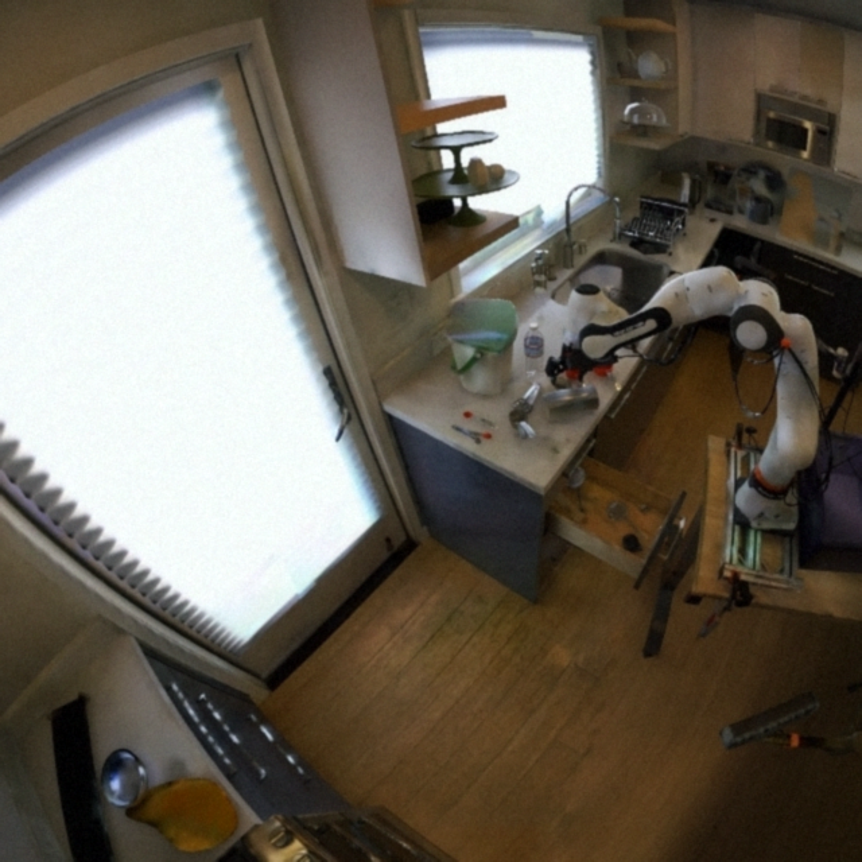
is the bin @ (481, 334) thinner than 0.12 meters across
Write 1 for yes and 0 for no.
0
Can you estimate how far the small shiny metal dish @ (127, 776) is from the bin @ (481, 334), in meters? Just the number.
1.57
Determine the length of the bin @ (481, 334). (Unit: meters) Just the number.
0.31
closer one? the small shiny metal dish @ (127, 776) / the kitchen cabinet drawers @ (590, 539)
small shiny metal dish
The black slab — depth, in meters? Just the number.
0.74
